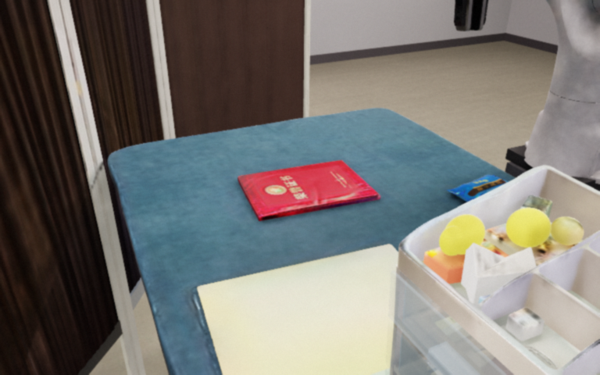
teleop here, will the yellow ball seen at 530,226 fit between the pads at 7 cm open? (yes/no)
Yes
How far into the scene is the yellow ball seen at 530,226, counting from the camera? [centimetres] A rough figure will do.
~38 cm
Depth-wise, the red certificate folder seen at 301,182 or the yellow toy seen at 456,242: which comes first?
The yellow toy
